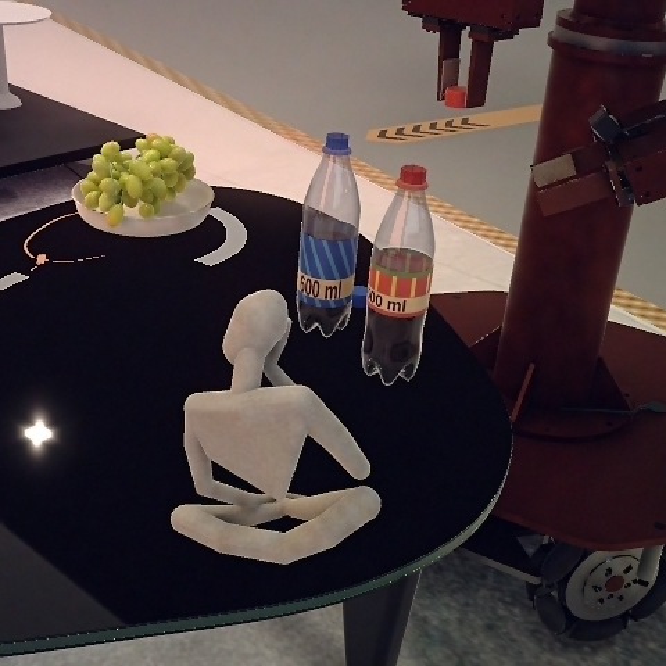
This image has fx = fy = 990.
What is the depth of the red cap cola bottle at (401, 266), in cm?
102.6
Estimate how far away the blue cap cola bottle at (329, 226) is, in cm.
109.3
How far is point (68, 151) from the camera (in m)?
2.49
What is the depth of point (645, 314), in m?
2.16
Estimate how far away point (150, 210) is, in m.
1.30
